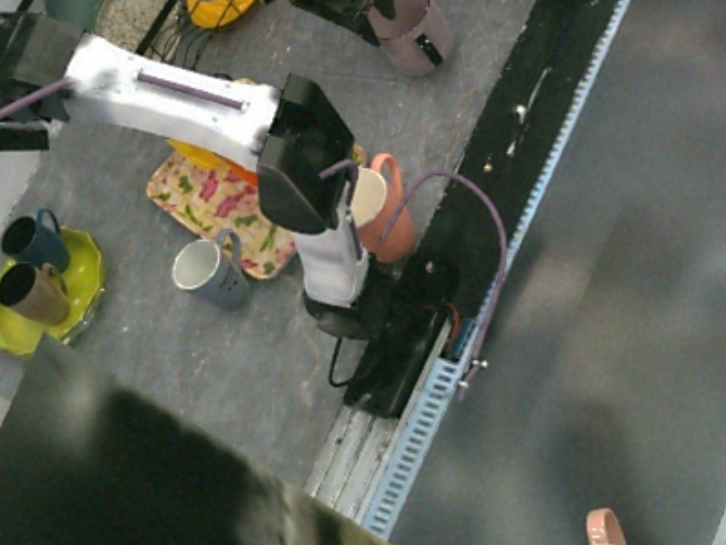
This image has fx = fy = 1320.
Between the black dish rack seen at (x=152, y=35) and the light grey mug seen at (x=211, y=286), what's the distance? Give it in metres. 0.38m
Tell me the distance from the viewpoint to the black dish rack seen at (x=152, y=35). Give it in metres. 1.77m
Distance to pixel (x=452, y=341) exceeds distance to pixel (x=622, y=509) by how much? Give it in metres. 0.20m
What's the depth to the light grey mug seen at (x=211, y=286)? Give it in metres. 1.60m
